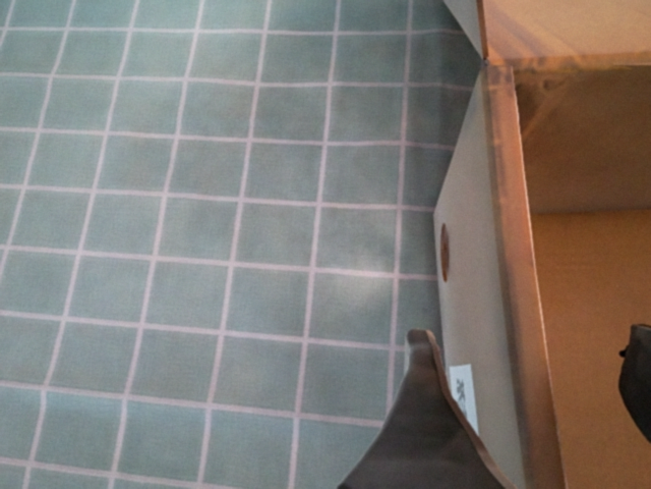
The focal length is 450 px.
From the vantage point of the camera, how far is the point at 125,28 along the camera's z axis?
305mm

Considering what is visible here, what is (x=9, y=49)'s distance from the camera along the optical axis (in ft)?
1.015

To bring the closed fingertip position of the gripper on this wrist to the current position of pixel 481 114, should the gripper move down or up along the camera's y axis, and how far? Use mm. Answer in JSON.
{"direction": "up", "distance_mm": 68}

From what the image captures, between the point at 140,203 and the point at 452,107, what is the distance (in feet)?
0.646

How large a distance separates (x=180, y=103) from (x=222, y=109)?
0.028 m

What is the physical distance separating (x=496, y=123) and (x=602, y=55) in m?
0.039

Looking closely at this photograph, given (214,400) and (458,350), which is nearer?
(458,350)

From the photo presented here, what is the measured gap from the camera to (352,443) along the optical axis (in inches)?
8.93

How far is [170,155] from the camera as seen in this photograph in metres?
0.277

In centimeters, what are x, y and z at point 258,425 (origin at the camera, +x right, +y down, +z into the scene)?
(-3.5, 9.4, 23.2)

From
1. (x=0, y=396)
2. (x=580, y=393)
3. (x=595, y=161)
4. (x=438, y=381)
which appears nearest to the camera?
(x=438, y=381)

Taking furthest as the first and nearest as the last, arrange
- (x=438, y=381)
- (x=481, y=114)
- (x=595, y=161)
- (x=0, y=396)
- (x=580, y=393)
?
(x=0, y=396) > (x=580, y=393) > (x=595, y=161) > (x=481, y=114) > (x=438, y=381)

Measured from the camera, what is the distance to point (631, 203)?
0.230 metres

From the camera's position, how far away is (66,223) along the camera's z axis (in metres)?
0.272

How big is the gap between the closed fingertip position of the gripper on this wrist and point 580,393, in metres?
0.134

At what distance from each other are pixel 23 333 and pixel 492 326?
25.8 cm

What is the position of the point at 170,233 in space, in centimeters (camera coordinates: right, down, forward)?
(-9.2, -0.6, 26.5)

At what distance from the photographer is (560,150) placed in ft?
0.584

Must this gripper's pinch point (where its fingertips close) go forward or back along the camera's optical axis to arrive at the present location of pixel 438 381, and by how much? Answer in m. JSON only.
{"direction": "back", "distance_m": 0.031}

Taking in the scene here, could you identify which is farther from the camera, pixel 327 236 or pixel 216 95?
pixel 216 95

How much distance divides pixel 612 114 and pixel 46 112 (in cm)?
31.8

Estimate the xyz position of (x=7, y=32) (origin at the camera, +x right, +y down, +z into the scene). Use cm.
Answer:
(-22.4, -15.0, 31.4)

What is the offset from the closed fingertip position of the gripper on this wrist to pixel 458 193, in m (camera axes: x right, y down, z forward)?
(0.000, -0.050, 0.059)

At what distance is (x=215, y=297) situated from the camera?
25.3 centimetres

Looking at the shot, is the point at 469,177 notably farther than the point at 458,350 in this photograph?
No

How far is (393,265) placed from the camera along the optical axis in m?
0.249

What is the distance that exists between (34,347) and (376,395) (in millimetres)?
195
